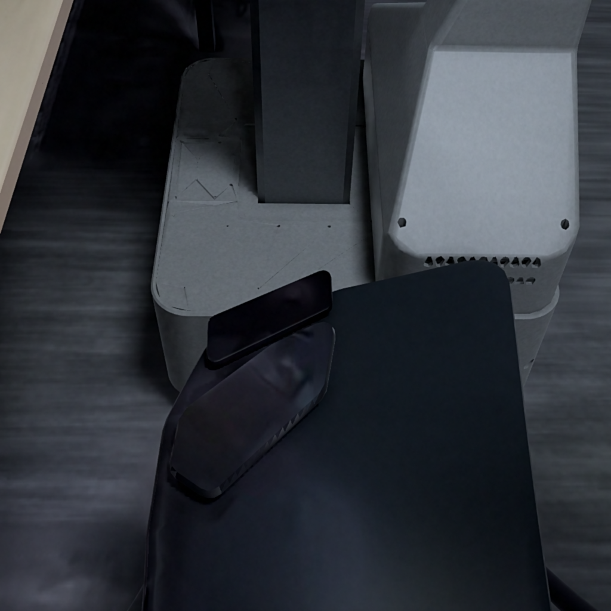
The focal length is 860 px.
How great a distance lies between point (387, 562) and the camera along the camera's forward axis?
2.215 ft

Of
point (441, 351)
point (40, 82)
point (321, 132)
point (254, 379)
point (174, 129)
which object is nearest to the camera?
point (40, 82)

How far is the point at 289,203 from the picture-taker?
45.05 inches

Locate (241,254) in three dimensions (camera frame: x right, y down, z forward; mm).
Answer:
(-80, -64, 1084)

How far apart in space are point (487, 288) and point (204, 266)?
1.227 ft

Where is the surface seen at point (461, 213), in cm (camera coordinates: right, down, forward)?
(17.3, -10.1, 95.7)

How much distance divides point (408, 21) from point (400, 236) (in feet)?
0.963

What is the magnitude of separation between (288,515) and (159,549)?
10.6 cm

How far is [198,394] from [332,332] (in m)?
0.133

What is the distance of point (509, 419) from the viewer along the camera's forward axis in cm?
75.8

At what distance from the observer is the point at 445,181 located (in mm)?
960

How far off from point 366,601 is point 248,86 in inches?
33.35

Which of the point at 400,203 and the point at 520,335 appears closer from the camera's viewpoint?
the point at 400,203

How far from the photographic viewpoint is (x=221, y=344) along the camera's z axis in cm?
79.7

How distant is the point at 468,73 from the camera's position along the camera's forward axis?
970 mm

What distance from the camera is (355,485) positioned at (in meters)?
0.714

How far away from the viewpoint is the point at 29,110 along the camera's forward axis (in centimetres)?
54.5

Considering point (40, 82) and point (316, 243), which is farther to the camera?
point (316, 243)

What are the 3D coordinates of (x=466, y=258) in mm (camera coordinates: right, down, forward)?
(178, -52, 955)

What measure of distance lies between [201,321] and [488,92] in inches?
16.67

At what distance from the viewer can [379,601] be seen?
2.160ft

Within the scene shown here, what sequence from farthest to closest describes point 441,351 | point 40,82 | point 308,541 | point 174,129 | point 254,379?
point 174,129 → point 441,351 → point 254,379 → point 308,541 → point 40,82

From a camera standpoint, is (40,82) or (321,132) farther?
(321,132)
